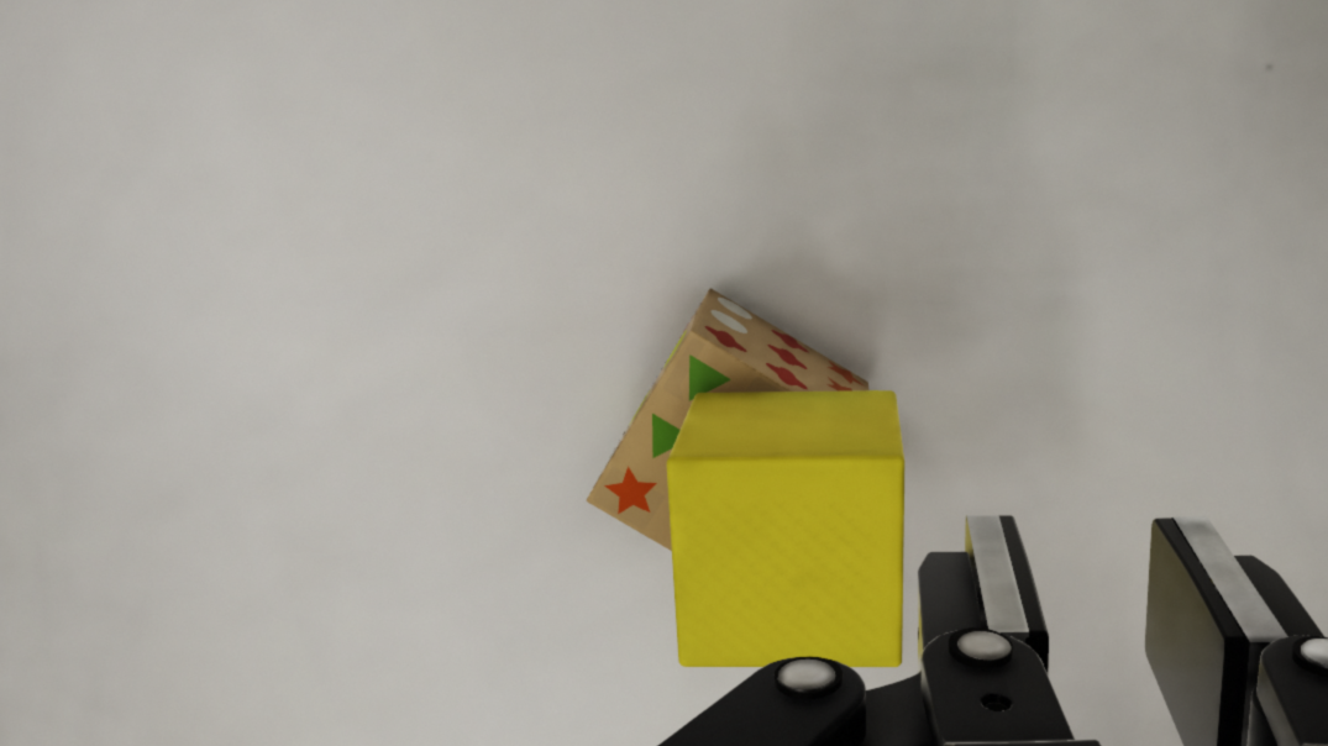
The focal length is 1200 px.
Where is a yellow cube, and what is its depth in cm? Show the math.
Pixel: (813, 478)
Endpoints: (671, 528), (903, 528)
Size in the image = 903 − 671 = 232 px
True size ≈ 4.9 cm
Depth = focal length × true size ÷ size in the image = 1200 × 4.9 ÷ 232 = 25.3 cm
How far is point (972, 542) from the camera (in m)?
0.155
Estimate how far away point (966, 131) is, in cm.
32.2
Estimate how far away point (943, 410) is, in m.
0.349
